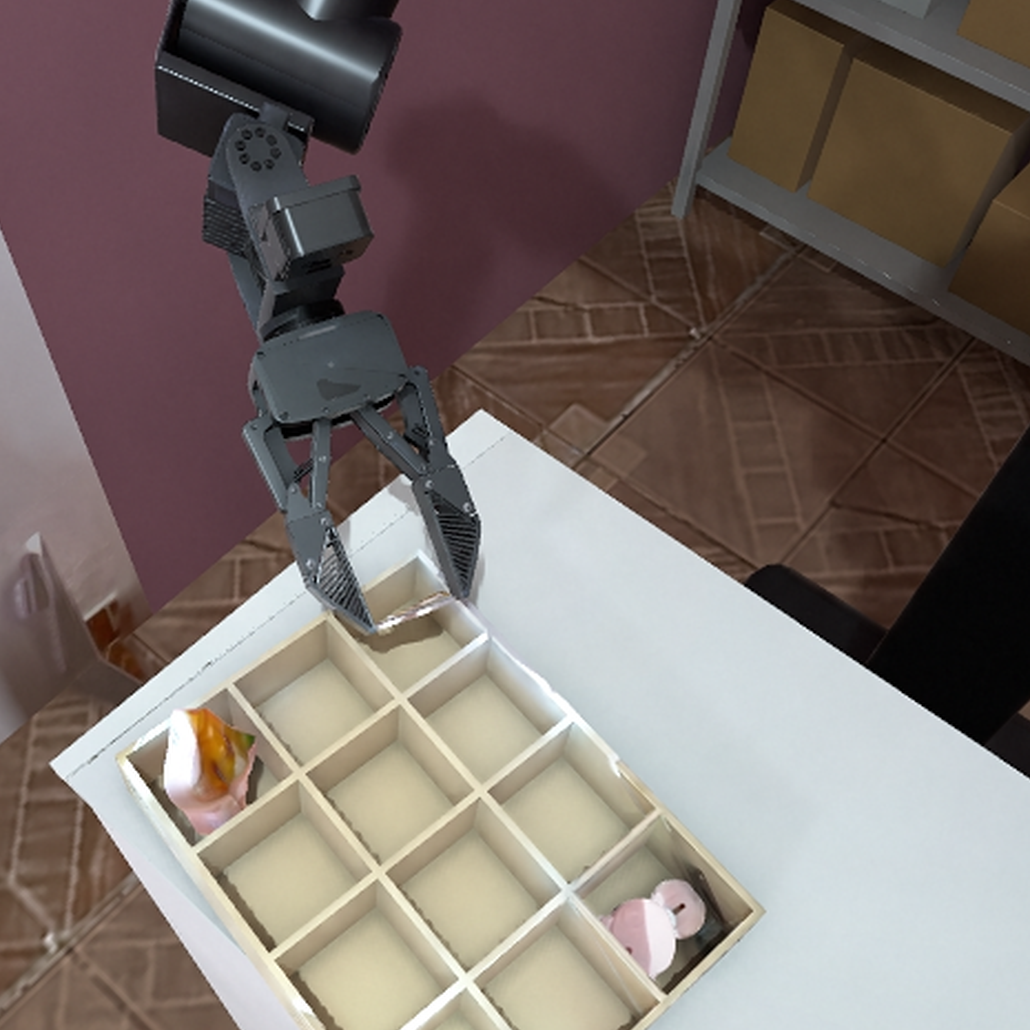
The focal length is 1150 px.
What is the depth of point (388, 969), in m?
0.624
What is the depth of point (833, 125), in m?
2.129
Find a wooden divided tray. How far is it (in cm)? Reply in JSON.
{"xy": [406, 871], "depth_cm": 63.3}
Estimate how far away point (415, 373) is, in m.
0.653
